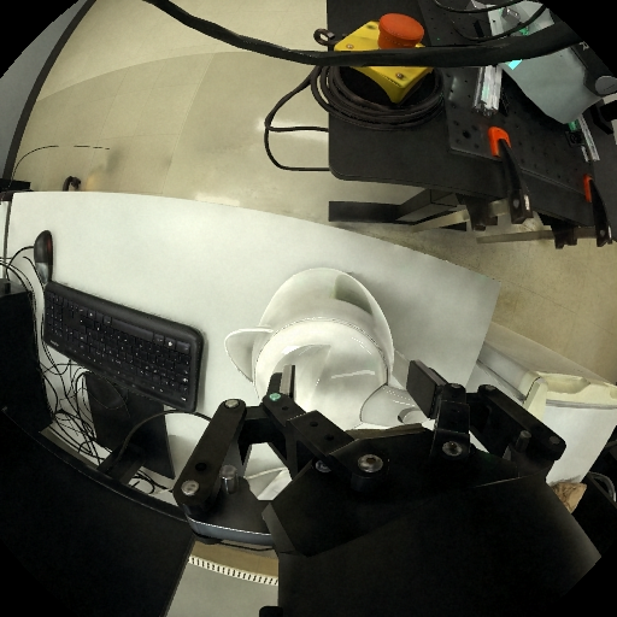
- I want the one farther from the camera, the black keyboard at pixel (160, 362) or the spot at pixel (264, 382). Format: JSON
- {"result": "black keyboard at pixel (160, 362)"}
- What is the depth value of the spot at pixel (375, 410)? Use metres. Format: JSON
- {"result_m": 0.189}
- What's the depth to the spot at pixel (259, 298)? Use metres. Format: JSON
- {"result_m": 0.393}
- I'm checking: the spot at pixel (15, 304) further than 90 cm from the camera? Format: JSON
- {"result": false}
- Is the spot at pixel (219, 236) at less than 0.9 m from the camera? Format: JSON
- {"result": true}
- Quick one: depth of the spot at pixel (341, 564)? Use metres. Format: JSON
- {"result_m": 0.028}
